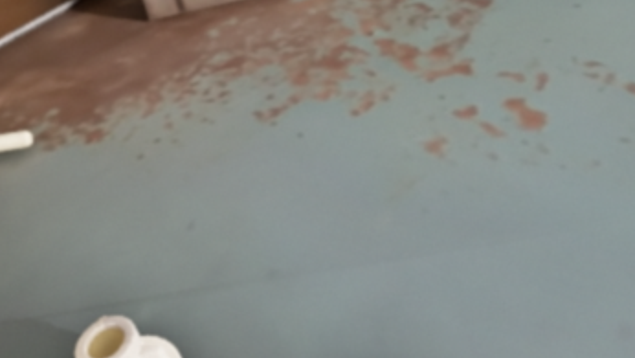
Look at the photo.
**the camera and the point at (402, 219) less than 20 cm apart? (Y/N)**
Y

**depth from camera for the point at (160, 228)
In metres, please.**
roughly 0.170 m

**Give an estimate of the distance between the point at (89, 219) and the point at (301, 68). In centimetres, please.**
roughly 10.0 cm

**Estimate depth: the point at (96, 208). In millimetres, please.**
roughly 180 mm

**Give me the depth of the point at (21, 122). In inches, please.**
roughly 8.8 in

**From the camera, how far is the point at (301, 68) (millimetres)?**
roughly 227 mm

